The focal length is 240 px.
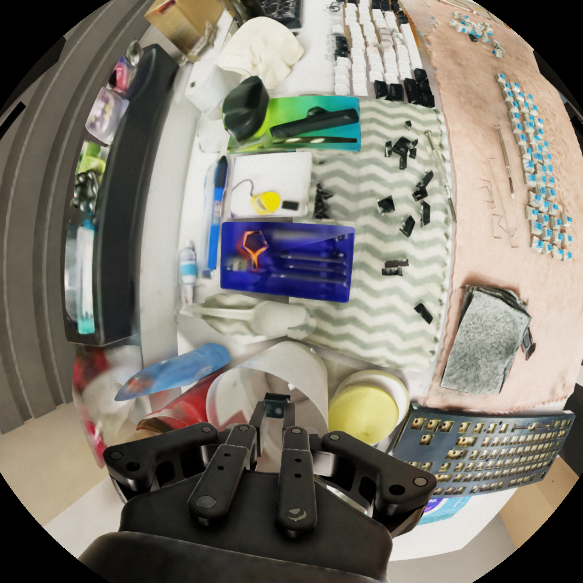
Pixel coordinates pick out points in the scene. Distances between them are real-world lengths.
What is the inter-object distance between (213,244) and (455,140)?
0.910 ft

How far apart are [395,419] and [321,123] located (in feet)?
0.958

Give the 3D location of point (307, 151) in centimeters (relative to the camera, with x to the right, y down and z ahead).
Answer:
(1.5, -13.5, 20.1)

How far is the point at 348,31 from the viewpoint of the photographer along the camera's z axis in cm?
17.4

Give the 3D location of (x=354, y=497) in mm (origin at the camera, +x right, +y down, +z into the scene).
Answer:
(28, 91, 74)

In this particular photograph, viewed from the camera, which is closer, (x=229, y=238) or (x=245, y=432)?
(x=245, y=432)

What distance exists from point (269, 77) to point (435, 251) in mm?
264

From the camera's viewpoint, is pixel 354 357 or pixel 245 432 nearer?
pixel 245 432

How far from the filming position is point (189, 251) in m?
0.232

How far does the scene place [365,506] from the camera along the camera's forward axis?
0.222 ft

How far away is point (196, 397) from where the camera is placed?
181 millimetres

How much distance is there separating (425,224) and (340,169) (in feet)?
0.302

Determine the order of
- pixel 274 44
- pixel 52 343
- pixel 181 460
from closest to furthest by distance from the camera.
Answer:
pixel 181 460 → pixel 274 44 → pixel 52 343

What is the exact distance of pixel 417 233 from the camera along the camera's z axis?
0.188 m

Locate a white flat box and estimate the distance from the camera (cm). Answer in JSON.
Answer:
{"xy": [253, 182], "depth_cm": 21.1}

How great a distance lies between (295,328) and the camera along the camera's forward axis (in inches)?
8.61

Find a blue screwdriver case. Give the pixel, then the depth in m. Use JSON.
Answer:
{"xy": [266, 270], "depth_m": 0.218}

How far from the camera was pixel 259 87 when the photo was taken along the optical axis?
0.167 meters

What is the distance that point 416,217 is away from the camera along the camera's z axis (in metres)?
0.187
